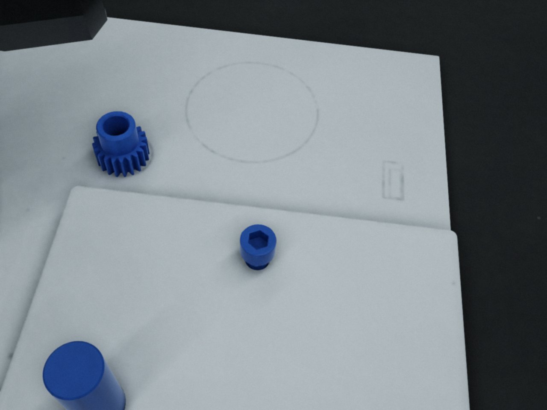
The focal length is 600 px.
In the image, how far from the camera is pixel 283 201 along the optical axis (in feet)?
0.826

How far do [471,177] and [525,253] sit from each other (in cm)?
4.2

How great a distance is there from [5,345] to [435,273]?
157 mm

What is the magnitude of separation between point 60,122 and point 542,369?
0.732 ft

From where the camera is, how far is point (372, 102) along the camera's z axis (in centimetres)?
28.5

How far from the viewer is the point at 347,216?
249 mm

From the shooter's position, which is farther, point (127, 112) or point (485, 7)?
point (485, 7)

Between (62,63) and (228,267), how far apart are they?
142 mm

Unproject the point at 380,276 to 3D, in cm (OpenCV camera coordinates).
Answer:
(3.9, 2.6, 22.0)

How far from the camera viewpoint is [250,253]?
0.206 m

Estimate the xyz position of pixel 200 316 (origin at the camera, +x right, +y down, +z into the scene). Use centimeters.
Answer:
(-2.5, 3.9, 20.8)

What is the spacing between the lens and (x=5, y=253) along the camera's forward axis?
23.1 cm

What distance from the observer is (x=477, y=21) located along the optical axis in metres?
0.331

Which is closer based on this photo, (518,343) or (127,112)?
(518,343)

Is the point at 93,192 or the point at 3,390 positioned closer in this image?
the point at 3,390

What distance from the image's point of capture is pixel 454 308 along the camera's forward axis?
21.5 centimetres

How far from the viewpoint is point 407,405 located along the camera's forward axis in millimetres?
195
